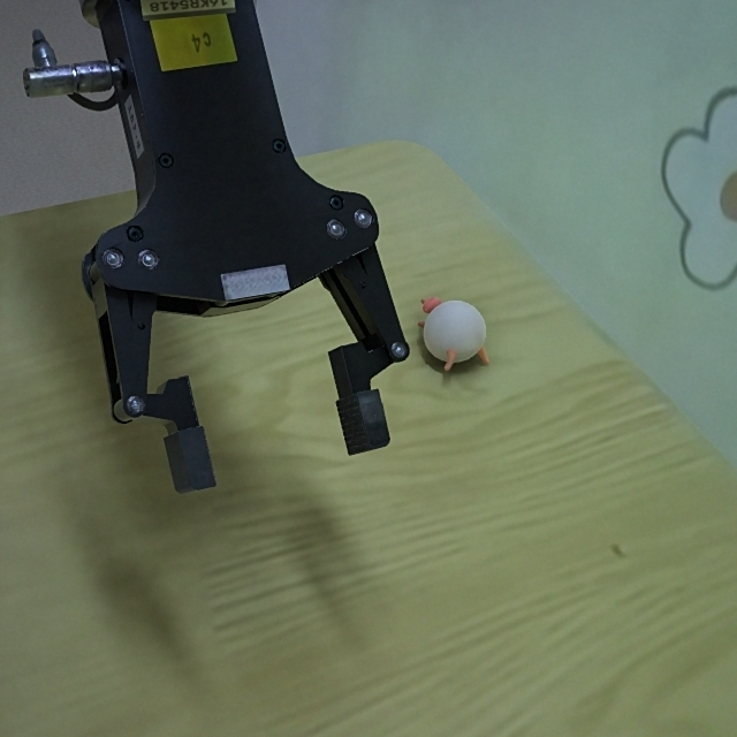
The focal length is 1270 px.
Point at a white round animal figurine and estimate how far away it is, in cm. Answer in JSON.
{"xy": [466, 328], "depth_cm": 54.5}
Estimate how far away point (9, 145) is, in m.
1.899
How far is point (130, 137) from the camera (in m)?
0.392
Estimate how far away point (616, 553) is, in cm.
49.5
